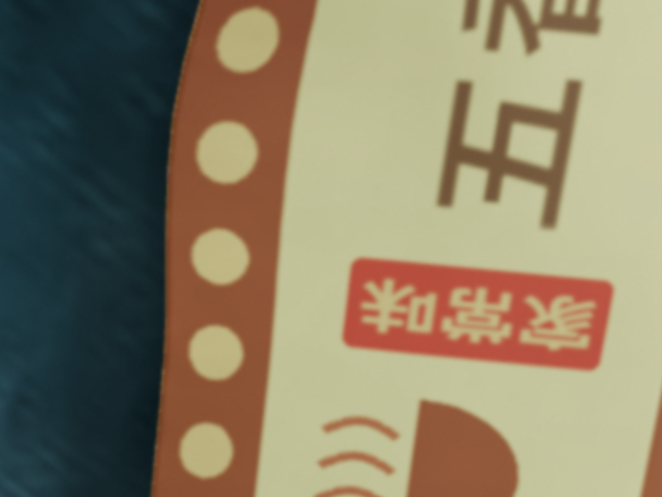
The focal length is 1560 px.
Input: What depth does the camera see the surface at (x=496, y=349) at?
Output: 15.4 centimetres.
Input: What depth does the camera see the surface at (x=188, y=81) at?
Output: 14.3 centimetres.
Input: What depth does the camera see the surface at (x=496, y=399) at?
Output: 15.6 centimetres.
